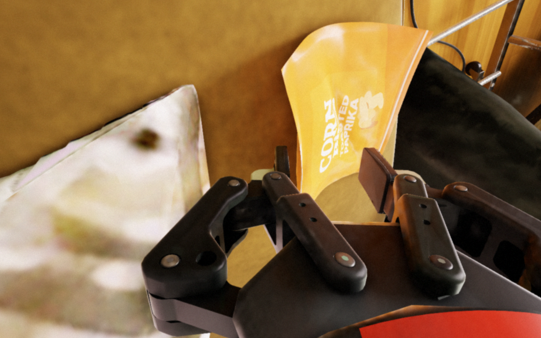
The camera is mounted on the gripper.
Measured from the camera, the closer of the metal clothes rack @ (513, 8) and the orange packet @ (358, 107) is the orange packet.
The distance of the orange packet @ (358, 107) from the metal clothes rack @ (513, 8) is about 39.1 inches.
From the surface at (311, 191) to the surface at (109, 270) it is 5.2 inches.
Along the camera's viewing axis, the surface at (311, 191) is 8.0 inches out.
In camera coordinates, the surface at (410, 202) has a depth of 4.0 inches.
